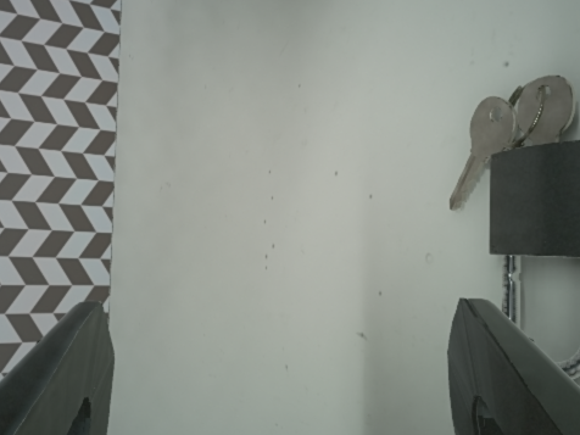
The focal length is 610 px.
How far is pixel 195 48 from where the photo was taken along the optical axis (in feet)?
1.321

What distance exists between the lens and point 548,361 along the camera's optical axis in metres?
0.079

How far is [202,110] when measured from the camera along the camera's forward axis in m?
0.385

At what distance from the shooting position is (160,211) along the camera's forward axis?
1.448 feet

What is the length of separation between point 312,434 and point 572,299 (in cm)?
13.7

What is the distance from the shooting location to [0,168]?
21.30 inches

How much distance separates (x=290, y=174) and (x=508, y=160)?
0.446ft

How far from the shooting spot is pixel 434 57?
0.212m

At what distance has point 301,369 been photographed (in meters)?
0.271

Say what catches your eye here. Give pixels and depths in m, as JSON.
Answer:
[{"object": "black padlock", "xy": [573, 185], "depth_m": 0.151}, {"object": "keys", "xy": [495, 134], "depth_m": 0.180}]

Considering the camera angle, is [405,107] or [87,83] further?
[87,83]

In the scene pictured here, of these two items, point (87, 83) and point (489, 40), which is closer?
point (489, 40)

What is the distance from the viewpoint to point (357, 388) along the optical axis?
0.237m

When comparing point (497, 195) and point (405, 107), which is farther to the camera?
point (405, 107)

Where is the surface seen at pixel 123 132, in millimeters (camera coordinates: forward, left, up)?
(536, 148, 76)

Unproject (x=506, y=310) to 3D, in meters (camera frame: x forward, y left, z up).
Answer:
(0.169, -0.059, -0.025)

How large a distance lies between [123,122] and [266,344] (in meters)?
0.312

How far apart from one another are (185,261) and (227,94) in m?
0.112
